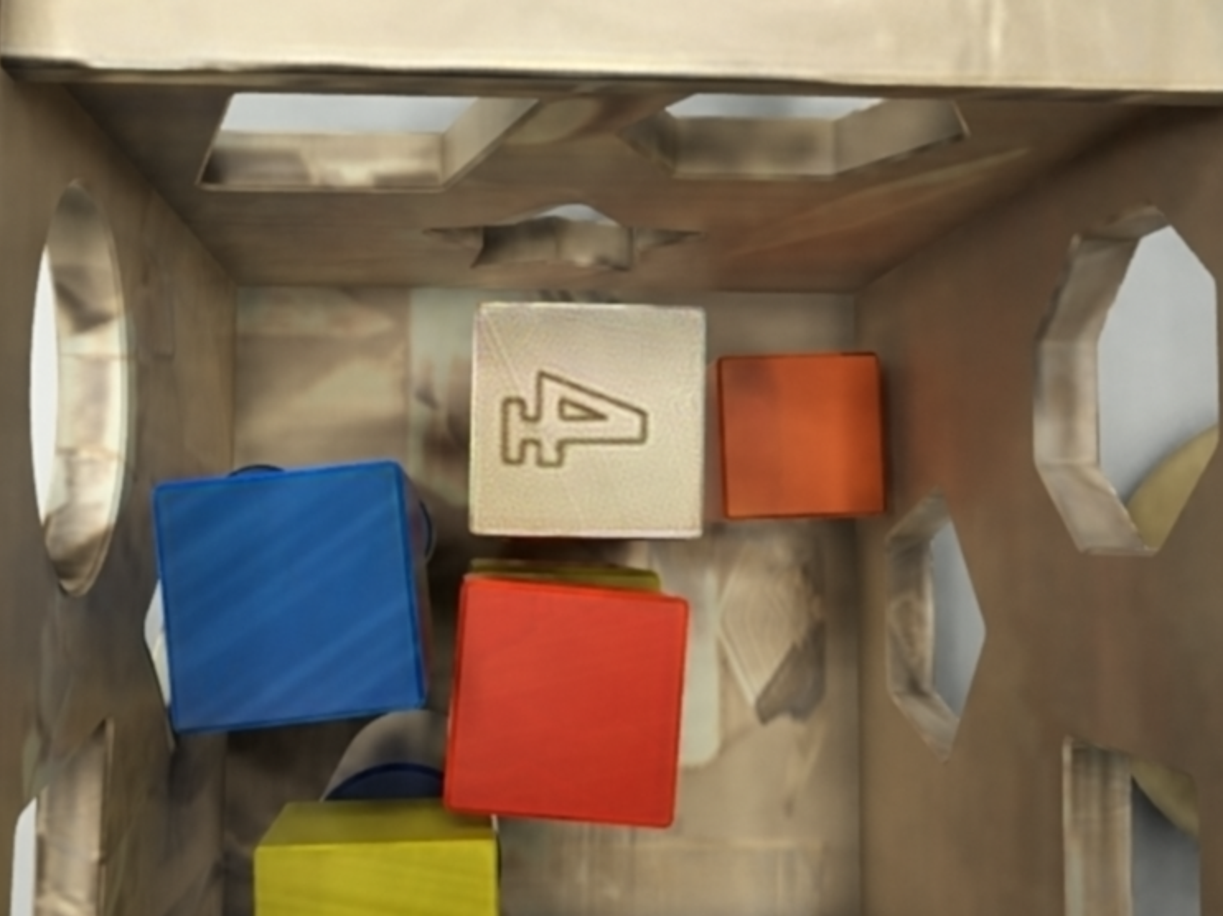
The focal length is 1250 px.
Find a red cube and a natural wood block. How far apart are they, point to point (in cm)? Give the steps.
Red cube: pixel (590, 659), depth ~ 15.5 cm
Natural wood block: pixel (569, 442), depth ~ 15.6 cm
Difference in the image plane ~ 2.7 cm
Depth difference = 15.6 - 15.5 = 0.1 cm
Total distance = sqrt(difference in the image plane**2 + depth difference**2) = sqrt(2.7**2 + 0.1**2) = 2.7 cm
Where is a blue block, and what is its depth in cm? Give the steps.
Pixel: (277, 570)
Opposite edges: (281, 471), (307, 721)
Apparent size = sqrt((307 - 281)**2 + (721 - 471)**2) = 251 px
True size ~ 2.9 cm
Depth = focal length * true size / apparent size = 1250 * 2.9 / 251 = 14.4 cm
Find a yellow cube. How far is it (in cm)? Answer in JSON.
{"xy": [407, 911], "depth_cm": 15.1}
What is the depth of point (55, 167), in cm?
13.2
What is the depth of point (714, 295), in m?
0.243
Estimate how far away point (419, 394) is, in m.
0.241
